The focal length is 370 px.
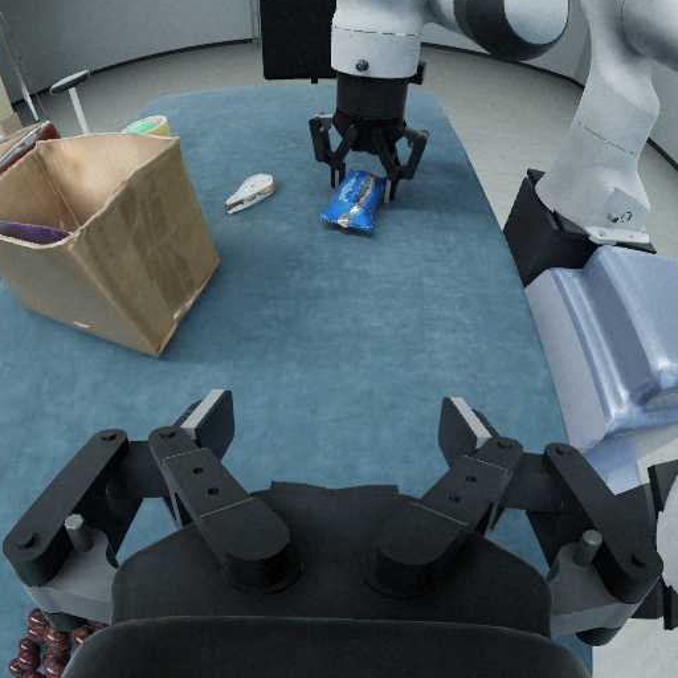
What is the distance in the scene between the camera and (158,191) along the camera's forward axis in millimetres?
243

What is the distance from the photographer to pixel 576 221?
17.17 inches

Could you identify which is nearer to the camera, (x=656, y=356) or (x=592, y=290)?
(x=656, y=356)

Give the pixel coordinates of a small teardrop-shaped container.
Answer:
(252, 190)

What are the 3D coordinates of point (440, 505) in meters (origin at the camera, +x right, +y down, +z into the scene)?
(0.020, 0.033, 0.066)

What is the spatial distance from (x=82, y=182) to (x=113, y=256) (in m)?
0.193

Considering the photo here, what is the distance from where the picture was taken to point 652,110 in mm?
275

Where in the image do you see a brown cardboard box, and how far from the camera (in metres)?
(119, 240), 0.221 metres

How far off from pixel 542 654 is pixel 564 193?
22.30 inches

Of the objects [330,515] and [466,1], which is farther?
[466,1]

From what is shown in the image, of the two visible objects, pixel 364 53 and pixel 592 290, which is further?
pixel 592 290

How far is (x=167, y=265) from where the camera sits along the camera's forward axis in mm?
288

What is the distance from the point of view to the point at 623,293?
1.167 ft

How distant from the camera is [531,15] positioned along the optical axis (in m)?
0.164

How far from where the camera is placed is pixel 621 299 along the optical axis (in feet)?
1.167

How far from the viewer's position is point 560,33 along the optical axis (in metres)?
0.179

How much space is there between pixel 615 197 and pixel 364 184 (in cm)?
35.9

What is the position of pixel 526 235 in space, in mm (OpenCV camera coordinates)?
(308, -172, 531)

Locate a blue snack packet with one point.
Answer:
(367, 191)

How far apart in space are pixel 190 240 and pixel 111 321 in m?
0.102
